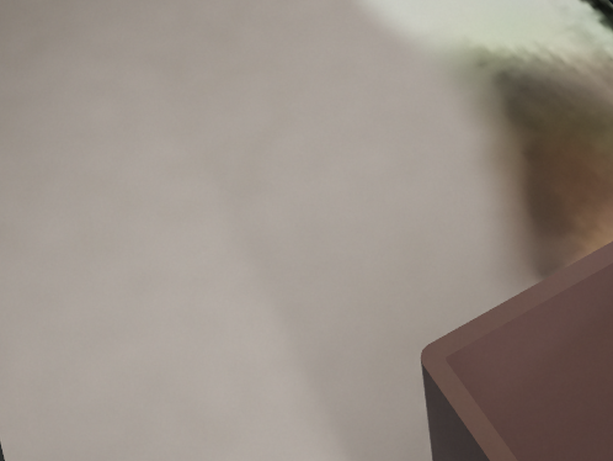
Between point [264, 424] and point [309, 106], the one closer to the camera is point [264, 424].
A string stretched from point [224, 417] to point [132, 444] would measure 4.1 centimetres.
Relative to the camera, point [132, 444] sits at a depth of 44.5 centimetres.
Looking through the camera, point [224, 417] is about 44.6 centimetres away.
As the crow flies, point [264, 424] to point [309, 106] is 18.1 centimetres.
Along the camera's viewing axis, point [107, 86] is 57.3 centimetres out.
The scene depth at point [507, 302] is 19.4 centimetres.
In camera coordinates, point [516, 266] has a depth of 46.8 centimetres.
